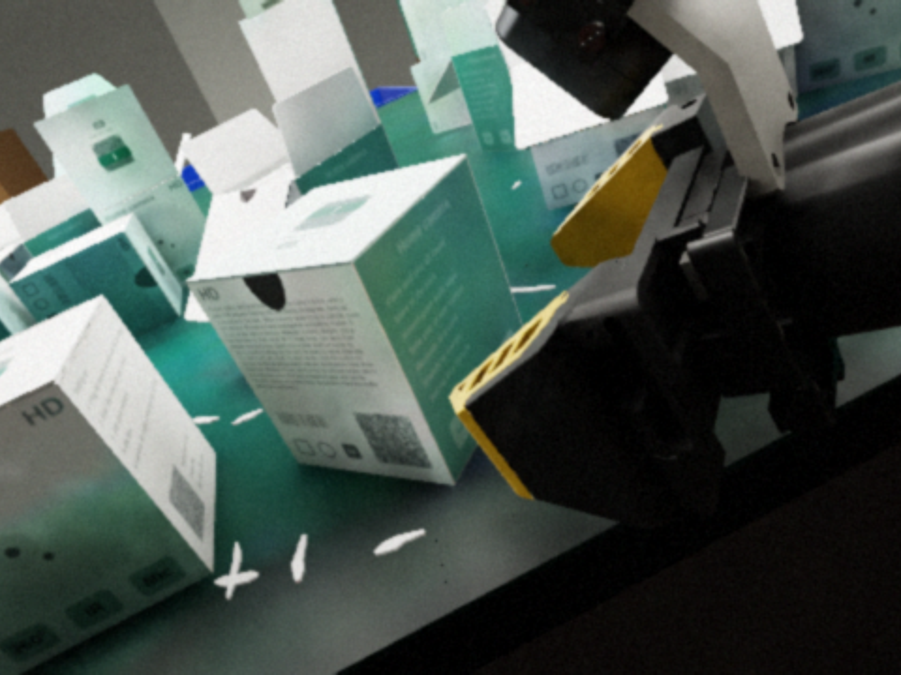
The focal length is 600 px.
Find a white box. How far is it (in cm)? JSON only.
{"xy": [413, 293], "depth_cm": 21.3}
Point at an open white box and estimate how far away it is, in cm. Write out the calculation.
Pixel: (81, 113)
Opposite edges: (90, 207), (168, 153)
Span in pixels = sqrt((168 - 90)^2 + (207 - 153)^2) = 95 px
Real span: about 8.7 cm
Depth = focal length * real span / span in pixels = 600 * 8.7 / 95 = 54.9 cm
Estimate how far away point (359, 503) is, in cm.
24.3
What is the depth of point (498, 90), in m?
0.565
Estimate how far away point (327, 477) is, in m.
0.265
